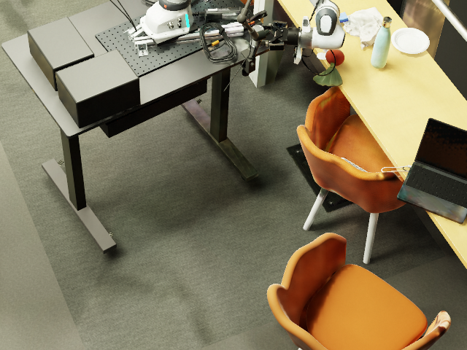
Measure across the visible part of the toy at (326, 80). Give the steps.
Real size: about 9.9 cm
Opposite edges: (318, 84), (339, 75)
Size in the image = sqrt((339 - 318)^2 + (84 - 75)^2) = 23 px
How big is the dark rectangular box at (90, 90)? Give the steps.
Real size: about 31.5 cm
Opposite edges: (62, 102), (135, 73)
Size in the image = sqrt((135 - 62)^2 + (102 - 73)^2) = 79 px
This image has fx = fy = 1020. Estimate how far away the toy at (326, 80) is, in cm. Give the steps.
Depth = focal length * real size / size in the image = 1020 * 9.9 / 23 = 439.0 cm
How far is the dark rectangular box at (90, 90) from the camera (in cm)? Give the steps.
Depth = focal length * real size / size in the image = 1020 * 31.5 / 79 = 406.7 cm
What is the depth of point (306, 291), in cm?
404.7
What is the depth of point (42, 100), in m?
4.038
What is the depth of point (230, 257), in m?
4.695
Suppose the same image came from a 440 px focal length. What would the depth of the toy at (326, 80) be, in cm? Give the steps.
Depth = focal length * real size / size in the image = 440 * 9.9 / 23 = 189.4 cm
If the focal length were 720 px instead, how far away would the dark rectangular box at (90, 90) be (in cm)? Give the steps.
Depth = focal length * real size / size in the image = 720 * 31.5 / 79 = 287.1 cm
